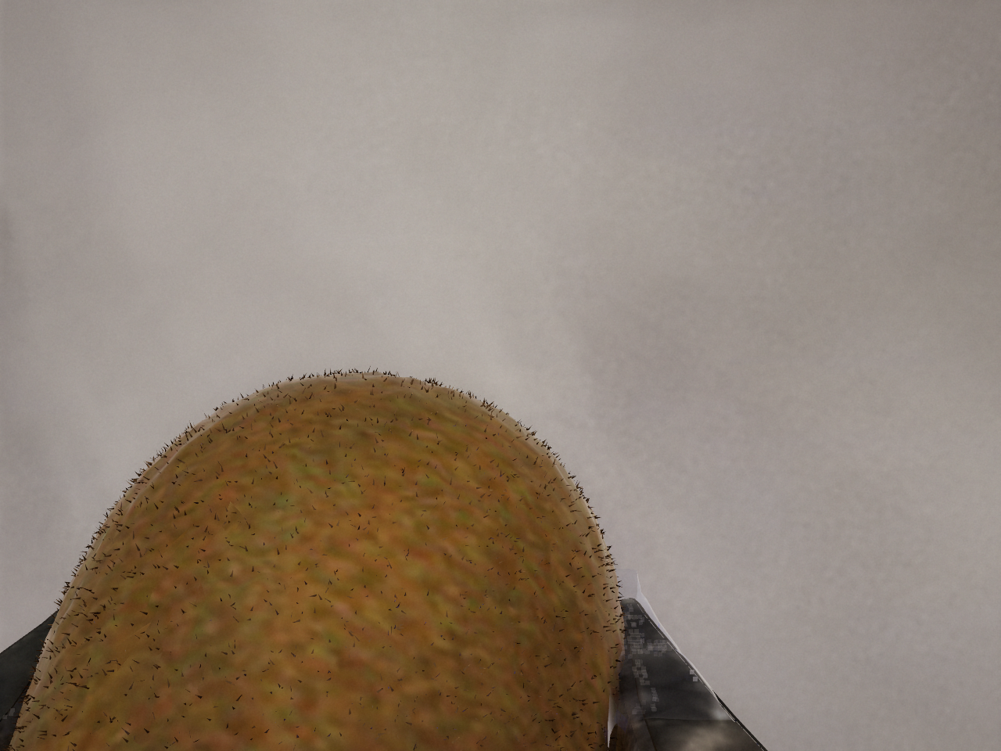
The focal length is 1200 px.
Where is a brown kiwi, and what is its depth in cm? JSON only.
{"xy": [342, 581], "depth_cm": 8.5}
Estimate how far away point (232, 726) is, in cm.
7.9
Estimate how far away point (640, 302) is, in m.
0.18
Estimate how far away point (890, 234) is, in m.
0.18
